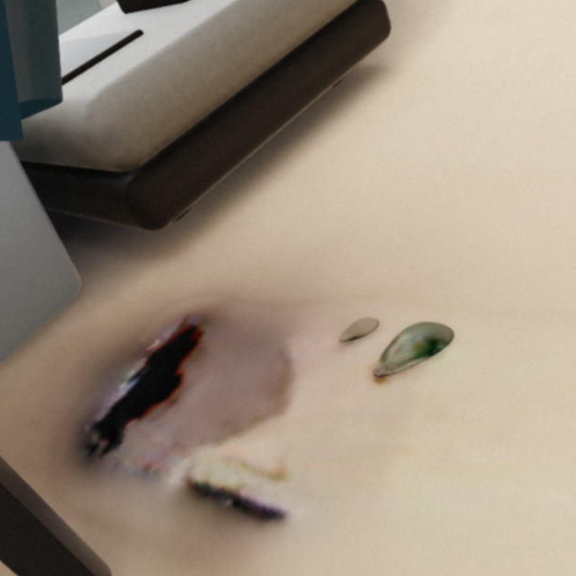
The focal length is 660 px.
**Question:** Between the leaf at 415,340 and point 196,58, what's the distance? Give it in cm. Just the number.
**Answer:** 40.6

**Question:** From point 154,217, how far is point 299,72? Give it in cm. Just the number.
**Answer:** 26.8

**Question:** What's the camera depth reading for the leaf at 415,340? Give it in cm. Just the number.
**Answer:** 50.4

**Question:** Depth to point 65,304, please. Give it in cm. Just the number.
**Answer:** 75.5

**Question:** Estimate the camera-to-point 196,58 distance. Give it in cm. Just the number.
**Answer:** 71.2

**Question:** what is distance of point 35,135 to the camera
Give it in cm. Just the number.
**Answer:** 74.7

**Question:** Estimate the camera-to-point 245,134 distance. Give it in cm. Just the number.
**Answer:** 76.4

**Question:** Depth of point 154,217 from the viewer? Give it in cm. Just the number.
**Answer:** 70.0

